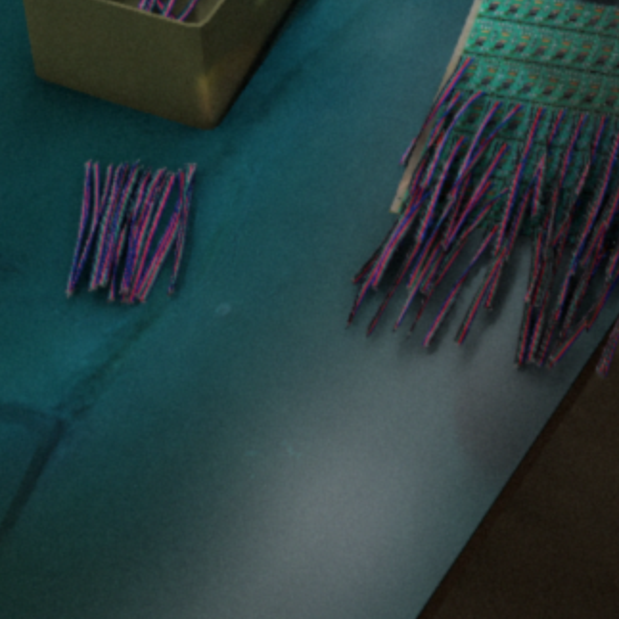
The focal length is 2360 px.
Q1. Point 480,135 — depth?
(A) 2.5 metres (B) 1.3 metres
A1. B

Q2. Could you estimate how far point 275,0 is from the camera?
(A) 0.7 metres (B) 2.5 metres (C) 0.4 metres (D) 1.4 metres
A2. D

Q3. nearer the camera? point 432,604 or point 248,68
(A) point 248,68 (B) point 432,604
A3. B

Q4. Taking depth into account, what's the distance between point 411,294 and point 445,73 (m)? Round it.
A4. 0.2 metres

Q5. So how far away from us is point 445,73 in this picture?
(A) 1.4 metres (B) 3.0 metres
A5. A

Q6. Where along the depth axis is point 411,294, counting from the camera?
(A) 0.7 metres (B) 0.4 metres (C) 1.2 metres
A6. C

